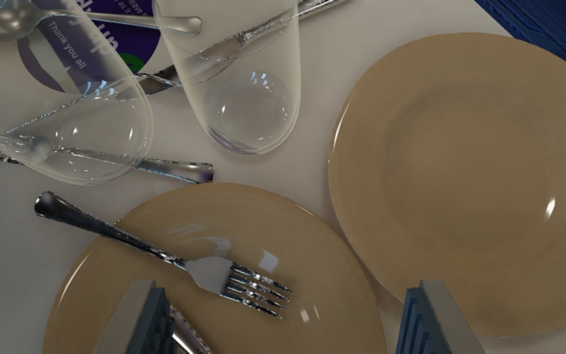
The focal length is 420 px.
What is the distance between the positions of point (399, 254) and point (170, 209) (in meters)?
0.164

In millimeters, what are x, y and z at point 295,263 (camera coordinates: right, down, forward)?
(9, 60, 295)

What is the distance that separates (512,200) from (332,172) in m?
0.137

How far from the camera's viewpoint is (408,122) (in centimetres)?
33.0

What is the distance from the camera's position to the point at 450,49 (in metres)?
0.333

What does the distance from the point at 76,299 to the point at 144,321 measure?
0.246m

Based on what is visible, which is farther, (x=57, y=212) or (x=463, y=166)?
(x=463, y=166)

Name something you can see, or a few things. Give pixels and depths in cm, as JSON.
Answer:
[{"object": "steel fork", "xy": [219, 275], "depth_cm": 29.7}, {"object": "steel spoon", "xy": [123, 20], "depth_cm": 35.5}]

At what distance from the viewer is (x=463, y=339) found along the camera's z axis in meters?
0.071

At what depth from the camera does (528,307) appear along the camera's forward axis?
281 millimetres

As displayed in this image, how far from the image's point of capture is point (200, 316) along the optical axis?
297 millimetres

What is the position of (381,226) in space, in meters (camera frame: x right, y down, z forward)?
(0.070, 0.035, 0.300)

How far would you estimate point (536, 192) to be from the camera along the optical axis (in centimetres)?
31.7

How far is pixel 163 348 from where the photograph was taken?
0.081 m

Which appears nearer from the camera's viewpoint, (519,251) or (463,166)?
(519,251)

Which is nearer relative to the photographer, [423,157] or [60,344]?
[60,344]

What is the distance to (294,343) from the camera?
0.953 ft

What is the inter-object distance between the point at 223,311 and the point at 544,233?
0.779ft
